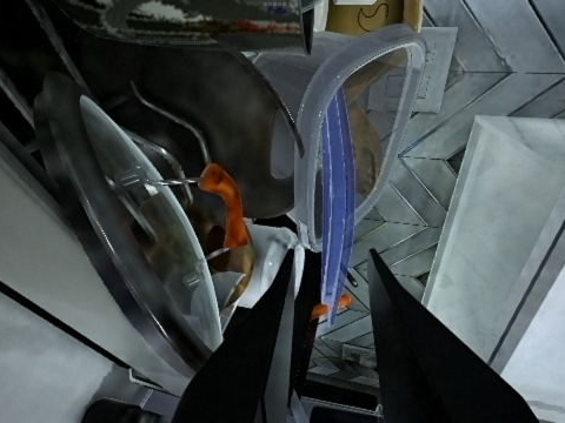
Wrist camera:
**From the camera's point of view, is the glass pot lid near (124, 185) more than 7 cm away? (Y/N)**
Y

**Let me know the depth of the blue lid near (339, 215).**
10.6 cm

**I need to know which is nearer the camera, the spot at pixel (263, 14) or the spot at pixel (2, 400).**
the spot at pixel (263, 14)

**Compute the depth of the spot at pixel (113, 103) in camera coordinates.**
17.5 cm

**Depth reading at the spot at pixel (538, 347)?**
24.6 cm

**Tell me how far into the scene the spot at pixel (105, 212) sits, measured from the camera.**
7.6 cm

